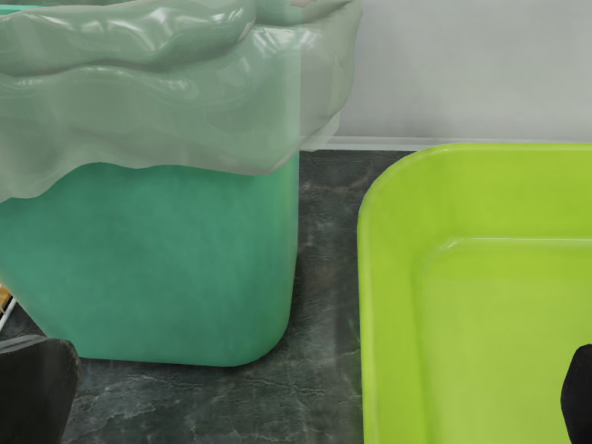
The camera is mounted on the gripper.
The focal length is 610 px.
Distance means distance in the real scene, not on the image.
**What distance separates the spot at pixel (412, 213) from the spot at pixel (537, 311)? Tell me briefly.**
It's about 4.4 in.

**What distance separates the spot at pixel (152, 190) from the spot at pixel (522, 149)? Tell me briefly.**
It's about 10.8 in.

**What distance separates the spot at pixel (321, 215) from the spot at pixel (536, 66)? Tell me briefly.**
It's about 8.9 in.

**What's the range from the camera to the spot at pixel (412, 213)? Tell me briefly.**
That's 17.2 in.

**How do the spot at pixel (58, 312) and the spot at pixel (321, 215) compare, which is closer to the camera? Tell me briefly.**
The spot at pixel (58, 312) is closer to the camera.

